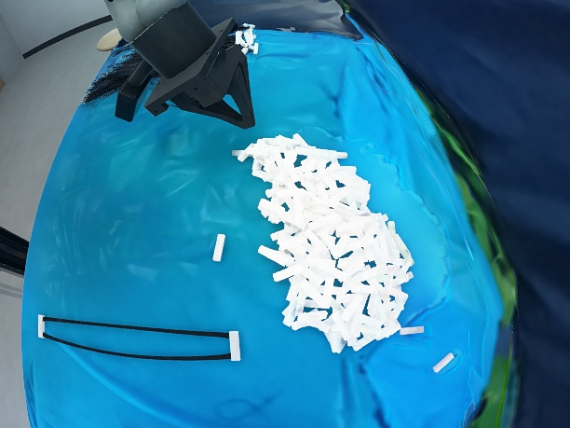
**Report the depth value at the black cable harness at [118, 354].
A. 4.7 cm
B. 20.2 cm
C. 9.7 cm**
B

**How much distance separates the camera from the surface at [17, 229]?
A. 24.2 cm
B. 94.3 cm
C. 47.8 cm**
B

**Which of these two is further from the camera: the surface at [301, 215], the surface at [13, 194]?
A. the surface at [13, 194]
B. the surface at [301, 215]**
A

